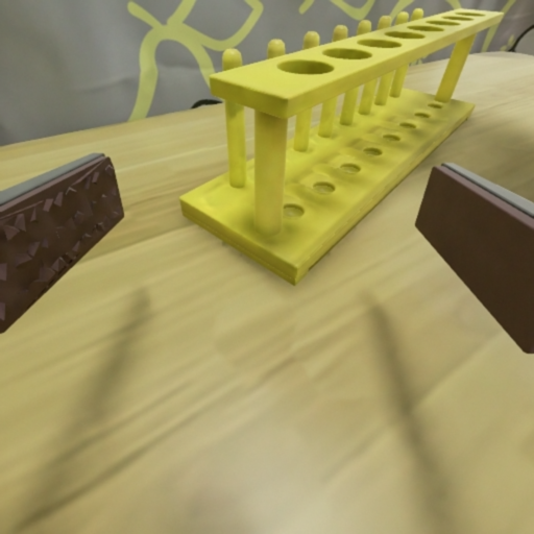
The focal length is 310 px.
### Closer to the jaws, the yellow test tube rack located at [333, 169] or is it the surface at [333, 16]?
the yellow test tube rack located at [333, 169]

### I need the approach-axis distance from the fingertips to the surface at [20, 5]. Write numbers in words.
seventeen centimetres

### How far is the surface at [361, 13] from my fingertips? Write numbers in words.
thirty-nine centimetres

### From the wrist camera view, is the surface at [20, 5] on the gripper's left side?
yes

